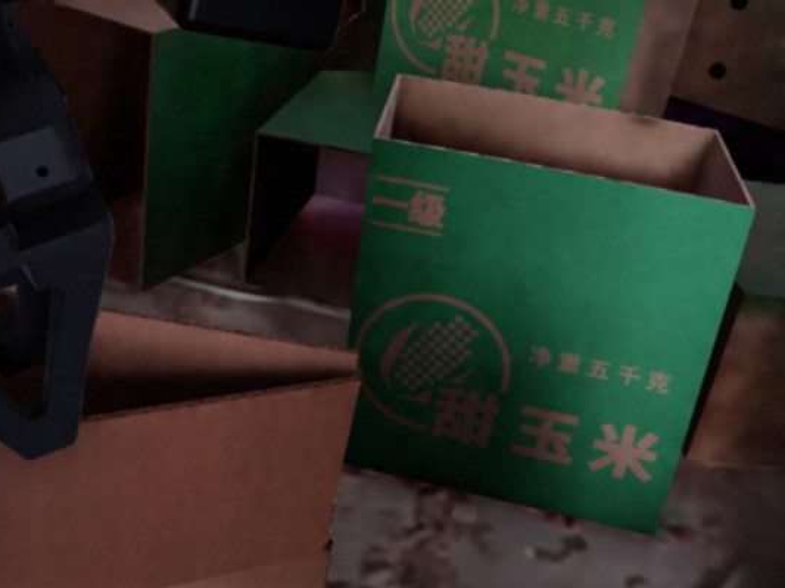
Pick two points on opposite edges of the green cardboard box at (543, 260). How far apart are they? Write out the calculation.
Physical size ~ 31.6 cm
Endpoints: (488, 498), (580, 104)
Size in pixels = sqrt((580 - 488)**2 + (498 - 104)**2) = 405 px
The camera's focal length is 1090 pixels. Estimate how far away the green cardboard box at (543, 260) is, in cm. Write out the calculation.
Distance from the camera = focal length * physical size / size in pixels = 1090 * 31.6 / 405 = 85.0 cm
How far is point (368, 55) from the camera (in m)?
1.222
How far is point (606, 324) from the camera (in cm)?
75.8
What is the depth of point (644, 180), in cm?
86.6
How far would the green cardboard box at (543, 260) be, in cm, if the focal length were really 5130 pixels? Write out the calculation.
Distance from the camera = focal length * physical size / size in pixels = 5130 * 31.6 / 405 = 400.3 cm
